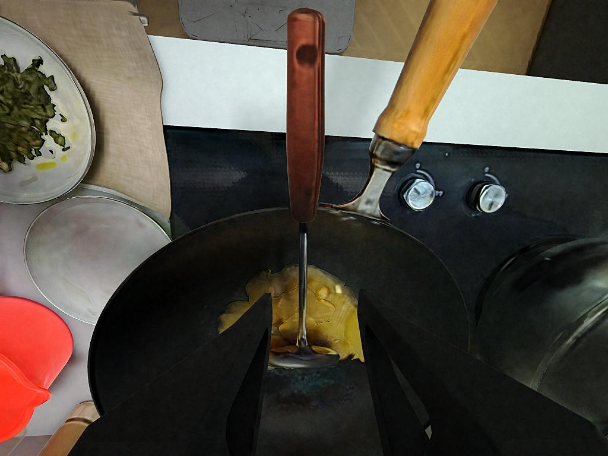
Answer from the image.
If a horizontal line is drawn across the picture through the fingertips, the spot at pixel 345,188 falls above it.
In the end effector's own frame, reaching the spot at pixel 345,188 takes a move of 2.0 inches right, 0.7 inches down and 9.6 inches forward.
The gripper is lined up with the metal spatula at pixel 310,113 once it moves 0.1 inches left and 3.0 inches up.
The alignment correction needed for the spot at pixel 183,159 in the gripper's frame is 6.0 inches left and 0.9 inches up.
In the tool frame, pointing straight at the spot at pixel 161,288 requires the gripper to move down.
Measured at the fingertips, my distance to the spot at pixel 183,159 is 10.9 inches.
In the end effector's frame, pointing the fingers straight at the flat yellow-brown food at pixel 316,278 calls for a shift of 0.4 inches right and 4.1 inches down.
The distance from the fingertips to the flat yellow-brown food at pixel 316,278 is 7.5 inches.
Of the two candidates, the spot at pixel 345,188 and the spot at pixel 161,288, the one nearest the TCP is the spot at pixel 161,288.
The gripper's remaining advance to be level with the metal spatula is 2.1 inches.
